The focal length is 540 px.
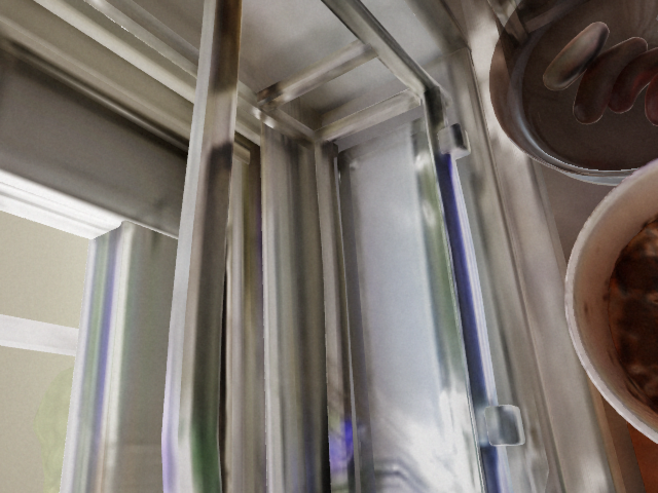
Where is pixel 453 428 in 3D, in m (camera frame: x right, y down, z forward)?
(0.055, 0.080, 0.236)

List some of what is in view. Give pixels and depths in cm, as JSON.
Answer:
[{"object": "reddish-brown elongated food", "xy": [632, 64], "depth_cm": 25.3}, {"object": "metal rack", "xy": [220, 29], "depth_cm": 14.5}]

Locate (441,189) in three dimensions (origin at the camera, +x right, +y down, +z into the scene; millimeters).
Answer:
(52, -26, 250)

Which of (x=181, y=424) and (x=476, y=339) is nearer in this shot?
(x=181, y=424)

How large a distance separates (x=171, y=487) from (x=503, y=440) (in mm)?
141

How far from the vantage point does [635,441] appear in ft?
0.729

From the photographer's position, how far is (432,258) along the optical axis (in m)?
0.267

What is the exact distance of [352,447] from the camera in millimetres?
244

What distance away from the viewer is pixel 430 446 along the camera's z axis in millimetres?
240

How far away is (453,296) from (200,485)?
0.557ft

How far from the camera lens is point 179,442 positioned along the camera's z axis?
0.102 meters

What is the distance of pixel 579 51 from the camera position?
0.265 metres

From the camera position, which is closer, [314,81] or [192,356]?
[192,356]

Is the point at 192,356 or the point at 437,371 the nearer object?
the point at 192,356

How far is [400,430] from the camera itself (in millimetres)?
250

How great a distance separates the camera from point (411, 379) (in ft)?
0.834

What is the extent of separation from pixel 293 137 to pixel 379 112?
0.165 ft

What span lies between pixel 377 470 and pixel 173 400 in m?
0.170
